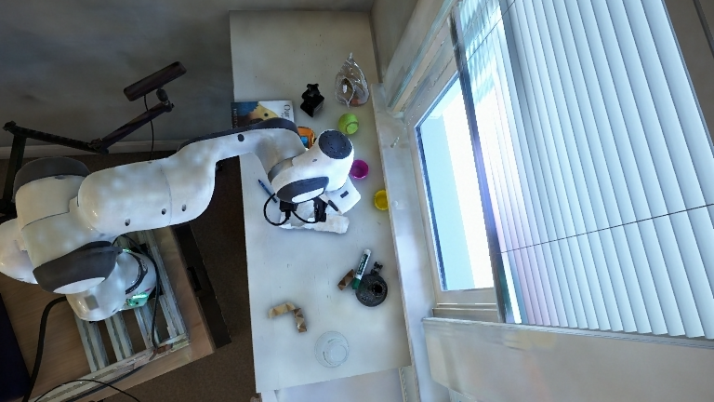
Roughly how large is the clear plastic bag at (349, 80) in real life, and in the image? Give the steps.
Real size ≈ 13.9 cm
Edge pixels: (344, 62), (356, 106)
Size in pixels = √((356 - 344)² + (106 - 62)²) = 46 px
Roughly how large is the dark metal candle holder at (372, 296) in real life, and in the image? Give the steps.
Real size ≈ 9.1 cm
Edge pixels: (365, 305), (379, 276)
Size in pixels = √((379 - 365)² + (305 - 276)²) = 32 px
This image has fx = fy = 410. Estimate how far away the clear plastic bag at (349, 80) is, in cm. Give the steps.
Distance from the camera = focal length × real size / size in pixels = 410 × 13.9 / 46 = 123.9 cm
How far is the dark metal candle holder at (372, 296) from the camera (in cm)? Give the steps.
Distance from the camera = focal length × real size / size in pixels = 410 × 9.1 / 32 = 116.6 cm
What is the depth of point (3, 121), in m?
1.759
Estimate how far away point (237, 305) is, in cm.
210.9
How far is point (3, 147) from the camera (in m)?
1.968
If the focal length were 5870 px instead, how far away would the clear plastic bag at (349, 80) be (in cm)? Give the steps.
Distance from the camera = focal length × real size / size in pixels = 5870 × 13.9 / 46 = 1773.8 cm
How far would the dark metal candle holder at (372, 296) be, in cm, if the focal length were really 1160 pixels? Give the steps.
Distance from the camera = focal length × real size / size in pixels = 1160 × 9.1 / 32 = 329.9 cm
